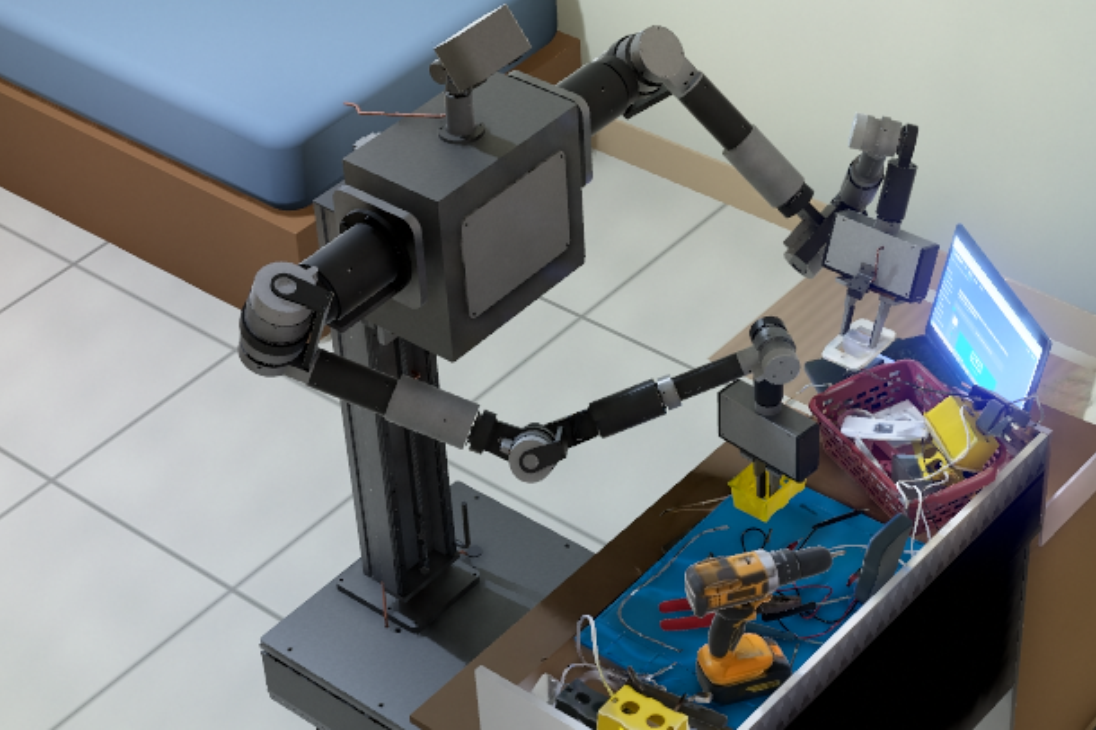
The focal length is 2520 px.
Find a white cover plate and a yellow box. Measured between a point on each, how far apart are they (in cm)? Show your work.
White cover plate: pixel (861, 427), depth ≈ 366.3 cm
Yellow box: pixel (940, 418), depth ≈ 359.4 cm
Difference in the image plane ≈ 10.3 cm
Depth difference = 366.3 − 359.4 = 6.9 cm
Distance = √(difference in the image plane² + depth difference²) = √(10.3² + 6.9²) = 12.4 cm
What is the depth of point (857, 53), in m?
5.222
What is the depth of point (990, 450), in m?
3.574
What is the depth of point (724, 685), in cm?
331.9
